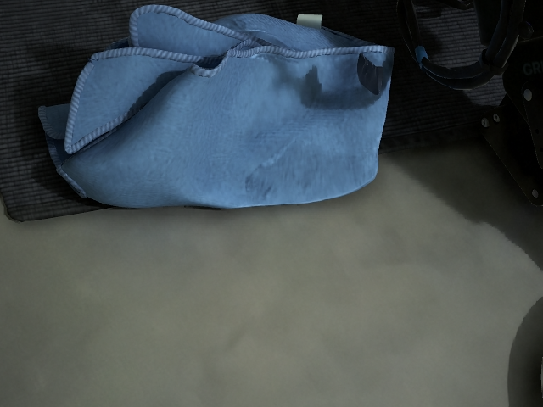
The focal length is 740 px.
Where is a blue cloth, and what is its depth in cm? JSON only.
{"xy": [306, 143], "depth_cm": 36.2}
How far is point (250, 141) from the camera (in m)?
0.362
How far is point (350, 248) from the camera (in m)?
0.364
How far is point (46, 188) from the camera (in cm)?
35.7
